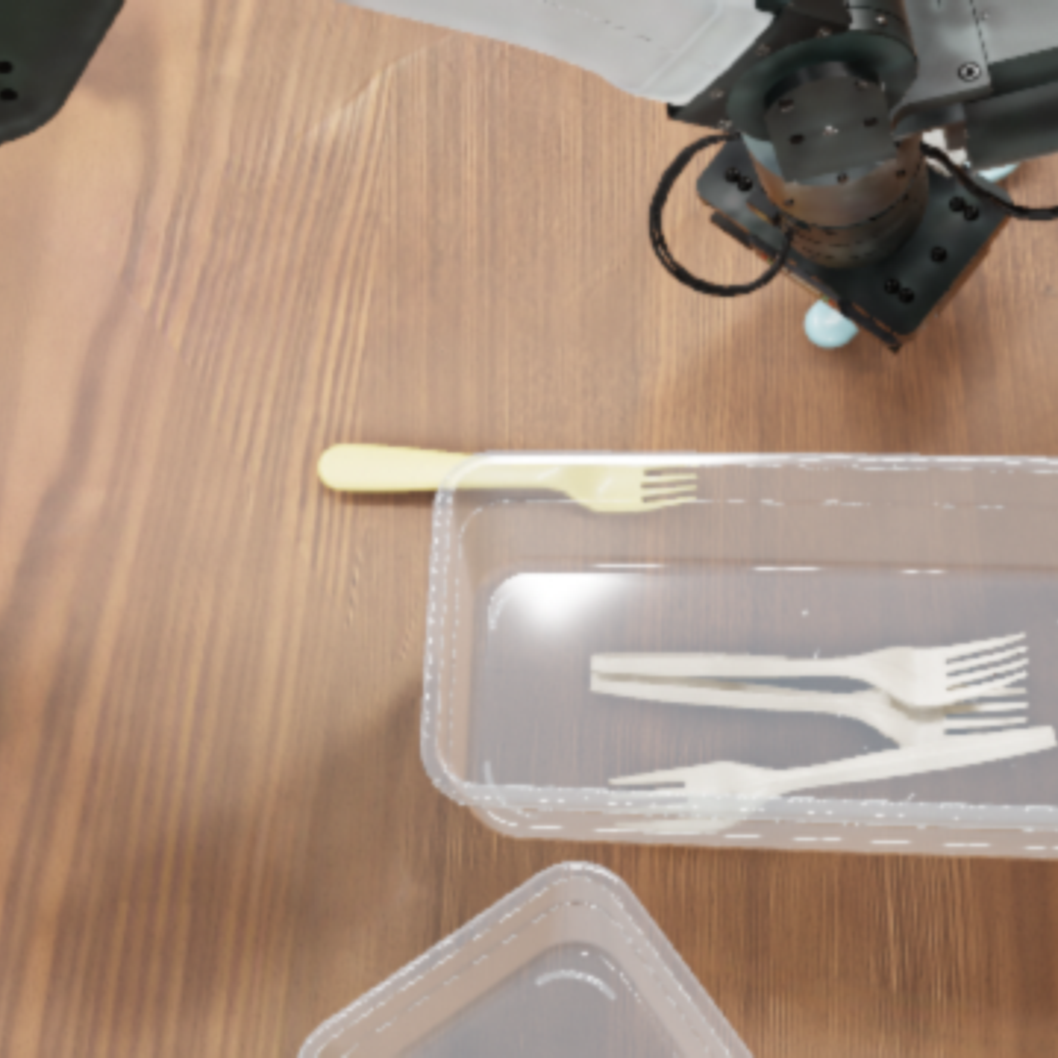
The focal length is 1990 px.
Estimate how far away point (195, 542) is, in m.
0.84
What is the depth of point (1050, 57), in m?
0.61
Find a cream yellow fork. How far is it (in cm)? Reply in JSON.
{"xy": [354, 459], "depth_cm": 83.8}
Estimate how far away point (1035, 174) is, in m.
0.86
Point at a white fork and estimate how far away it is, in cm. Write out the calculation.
Position in the image: (706, 777)
Edges: (685, 785), (1057, 744)
Size in pixels = √((1057 − 685)² + (785 − 744)²) = 374 px
Real size ≈ 14.0 cm
Distance = focal length × real size / size in pixels = 1990 × 14.0 / 374 = 74.5 cm
